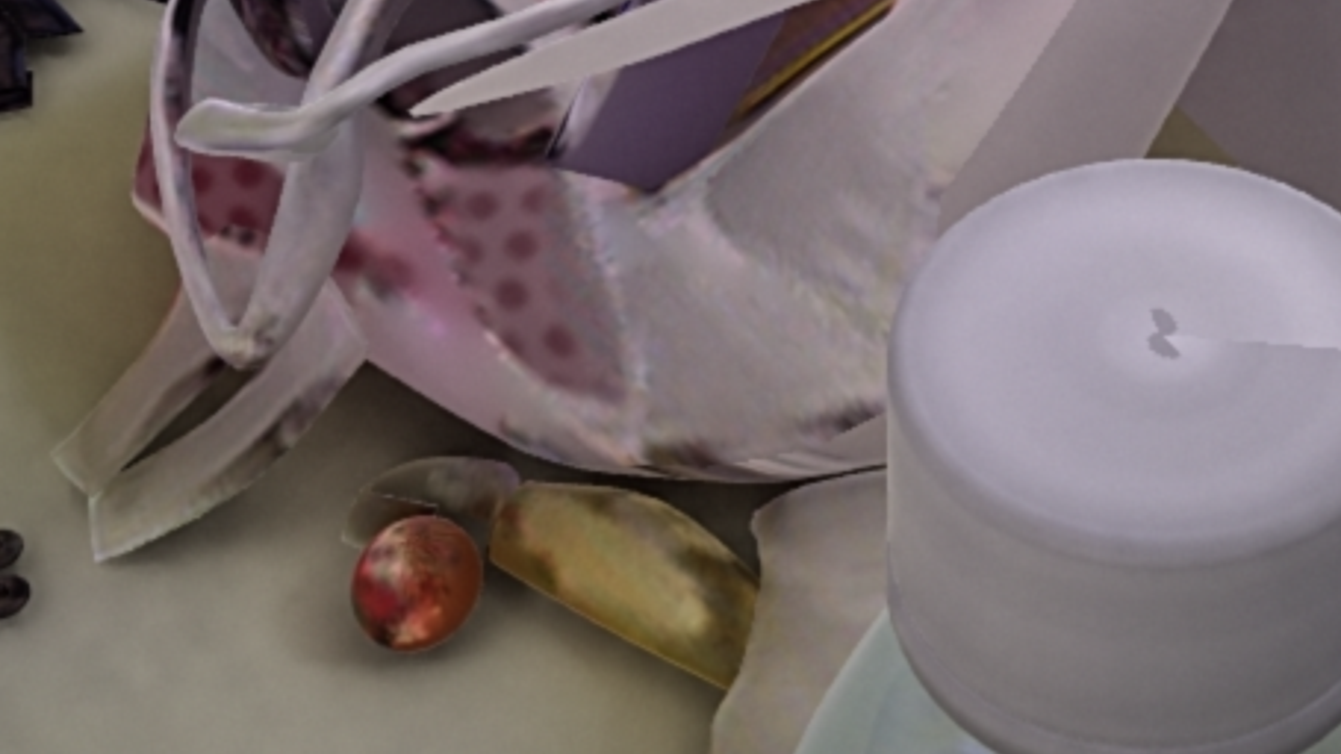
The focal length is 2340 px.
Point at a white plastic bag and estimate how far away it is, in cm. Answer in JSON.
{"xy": [632, 222], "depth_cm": 40.5}
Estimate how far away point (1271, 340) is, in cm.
13.3
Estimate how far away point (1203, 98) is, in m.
0.484
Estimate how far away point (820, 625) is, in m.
0.367
